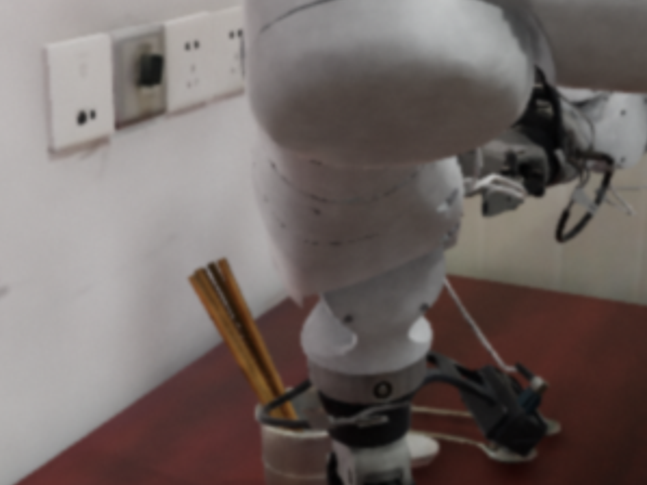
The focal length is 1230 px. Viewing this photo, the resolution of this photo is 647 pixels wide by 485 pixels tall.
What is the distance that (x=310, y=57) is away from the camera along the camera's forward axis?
1.290 feet

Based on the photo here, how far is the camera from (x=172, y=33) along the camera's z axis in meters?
1.20

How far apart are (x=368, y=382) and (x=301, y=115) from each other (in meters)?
0.36

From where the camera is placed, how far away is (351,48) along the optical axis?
15.25 inches

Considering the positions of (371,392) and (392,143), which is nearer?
(392,143)

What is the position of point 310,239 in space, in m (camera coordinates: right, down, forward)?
(-0.006, -0.001, 0.594)

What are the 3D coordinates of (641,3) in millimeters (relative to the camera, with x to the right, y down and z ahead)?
(104, -79, 401)

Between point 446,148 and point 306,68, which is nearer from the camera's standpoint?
point 306,68

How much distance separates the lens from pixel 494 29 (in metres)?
0.40

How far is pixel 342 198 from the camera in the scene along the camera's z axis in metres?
0.54

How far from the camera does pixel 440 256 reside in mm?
705

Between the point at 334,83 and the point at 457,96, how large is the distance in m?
0.04

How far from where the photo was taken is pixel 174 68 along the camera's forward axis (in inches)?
47.55

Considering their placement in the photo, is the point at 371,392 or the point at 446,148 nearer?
the point at 446,148

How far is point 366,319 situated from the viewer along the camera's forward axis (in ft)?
2.33

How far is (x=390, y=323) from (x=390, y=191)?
0.595 ft

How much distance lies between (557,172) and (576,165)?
0.083 ft

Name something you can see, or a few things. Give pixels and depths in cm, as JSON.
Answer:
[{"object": "white wall socket panel", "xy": [174, 61], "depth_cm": 120.6}]
